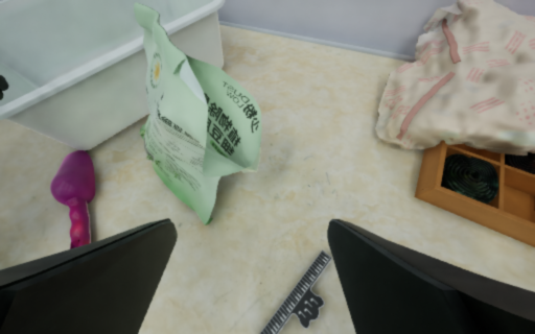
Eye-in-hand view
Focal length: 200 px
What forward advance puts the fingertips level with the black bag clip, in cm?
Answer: 2.4
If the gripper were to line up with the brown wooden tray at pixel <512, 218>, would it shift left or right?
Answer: right
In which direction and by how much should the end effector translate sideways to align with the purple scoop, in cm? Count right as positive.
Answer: -31.7
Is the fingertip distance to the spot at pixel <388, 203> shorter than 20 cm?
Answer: Nope.
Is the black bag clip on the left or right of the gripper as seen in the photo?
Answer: right
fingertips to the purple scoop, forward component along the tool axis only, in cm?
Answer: 16.9
